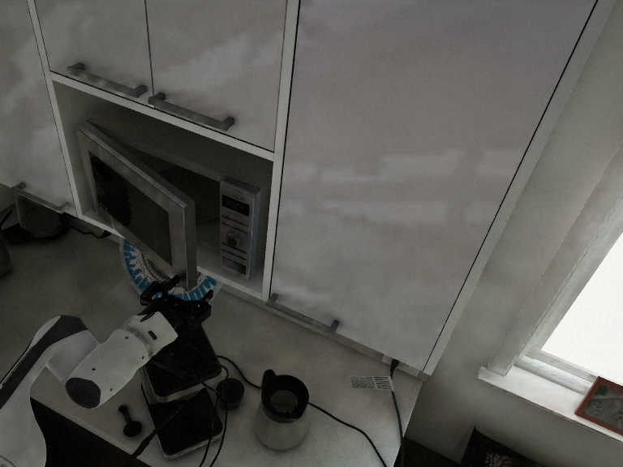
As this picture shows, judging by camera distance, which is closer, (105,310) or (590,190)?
(590,190)

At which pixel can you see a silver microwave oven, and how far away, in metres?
(244,197), 1.079 metres

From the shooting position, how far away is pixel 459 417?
69.91 inches

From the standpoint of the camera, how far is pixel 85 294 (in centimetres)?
181.2

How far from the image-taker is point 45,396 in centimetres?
151.3

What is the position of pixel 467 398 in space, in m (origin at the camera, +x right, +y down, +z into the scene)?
(0.521, 0.551, 1.700)

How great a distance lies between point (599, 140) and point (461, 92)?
0.49m

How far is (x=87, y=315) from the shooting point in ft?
5.73

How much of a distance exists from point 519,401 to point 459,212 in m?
1.01

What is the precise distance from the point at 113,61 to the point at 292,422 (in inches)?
39.32

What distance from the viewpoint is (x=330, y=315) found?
1.17 m

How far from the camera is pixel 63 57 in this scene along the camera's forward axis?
1055 mm

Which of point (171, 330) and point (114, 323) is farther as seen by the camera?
point (114, 323)

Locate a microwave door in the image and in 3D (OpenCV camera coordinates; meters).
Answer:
[116, 191], at (-0.456, -0.098, 1.191)

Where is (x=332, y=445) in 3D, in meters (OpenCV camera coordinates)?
(0.064, 0.627, 1.505)

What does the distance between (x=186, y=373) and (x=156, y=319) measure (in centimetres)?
16.4

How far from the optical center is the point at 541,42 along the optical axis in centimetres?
66.8

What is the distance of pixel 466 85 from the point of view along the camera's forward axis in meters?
0.74

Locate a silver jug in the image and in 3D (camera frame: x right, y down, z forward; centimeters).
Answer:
(280,396), at (-9.5, 49.7, 154.8)

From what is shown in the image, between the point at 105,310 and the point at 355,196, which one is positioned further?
the point at 105,310
